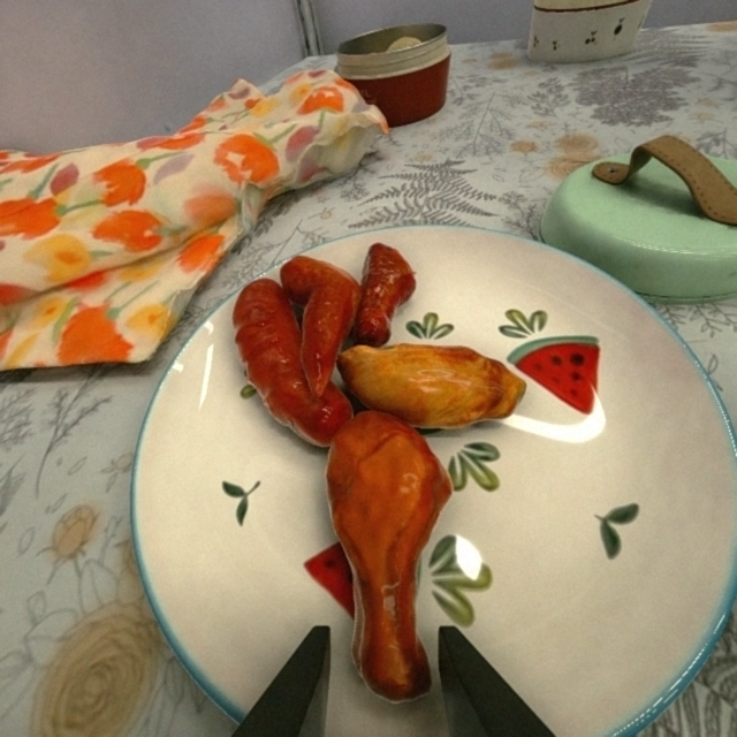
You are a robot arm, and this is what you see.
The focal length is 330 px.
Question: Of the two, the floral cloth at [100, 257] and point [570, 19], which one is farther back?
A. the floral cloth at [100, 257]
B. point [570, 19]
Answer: B

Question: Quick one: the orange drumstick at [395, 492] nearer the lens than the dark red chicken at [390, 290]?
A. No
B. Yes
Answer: B

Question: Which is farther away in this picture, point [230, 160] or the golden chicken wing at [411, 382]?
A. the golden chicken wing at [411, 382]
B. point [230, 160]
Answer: B

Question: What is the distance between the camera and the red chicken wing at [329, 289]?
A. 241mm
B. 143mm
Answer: B

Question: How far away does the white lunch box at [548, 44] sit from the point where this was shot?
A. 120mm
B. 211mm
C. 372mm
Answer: C

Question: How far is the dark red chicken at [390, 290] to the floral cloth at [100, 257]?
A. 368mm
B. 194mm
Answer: B

